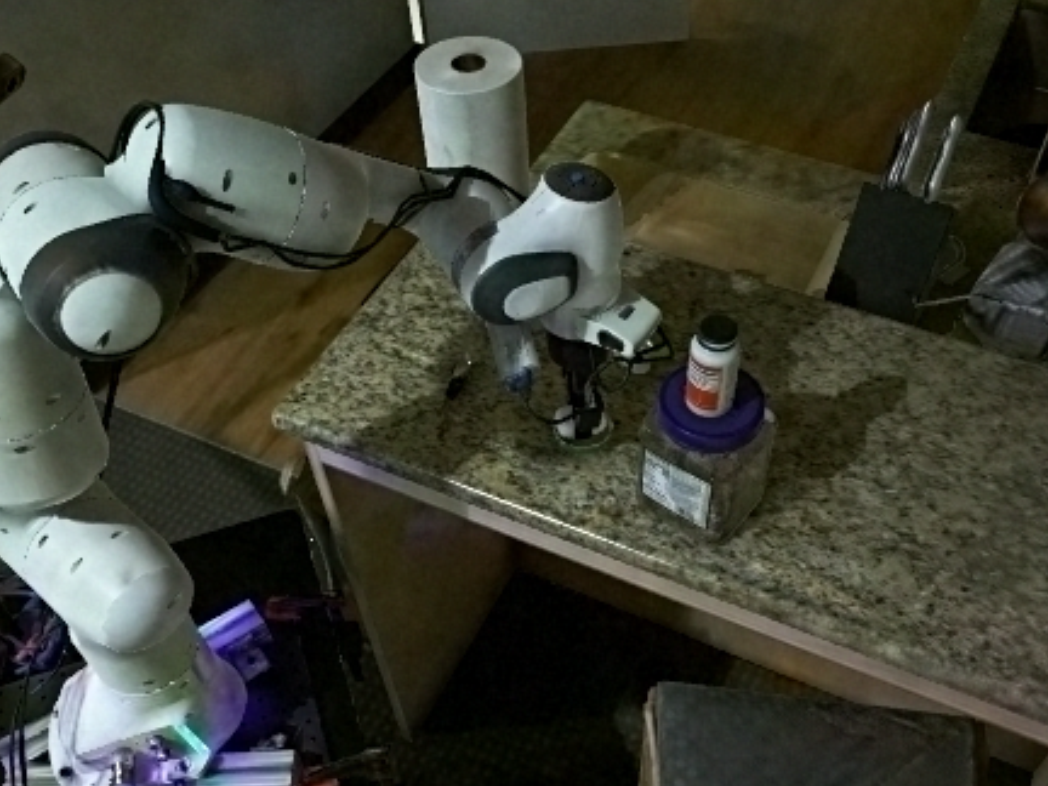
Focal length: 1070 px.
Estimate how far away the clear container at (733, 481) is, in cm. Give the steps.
True size ≈ 14.5 cm
Edges: (638, 472), (766, 477)
Size in the image = √((766 - 638)² + (477 - 472)²) = 128 px
Depth = focal length · true size / size in the image = 1070 · 14.5 / 128 = 121.2 cm
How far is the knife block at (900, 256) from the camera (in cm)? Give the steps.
True size ≈ 13.5 cm
Edges: (844, 238), (938, 269)
Size in the image = √((938 - 844)² + (269 - 238)²) = 99 px
Depth = focal length · true size / size in the image = 1070 · 13.5 / 99 = 145.9 cm
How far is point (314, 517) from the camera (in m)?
2.022
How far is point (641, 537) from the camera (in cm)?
123.8
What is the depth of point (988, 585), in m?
1.197
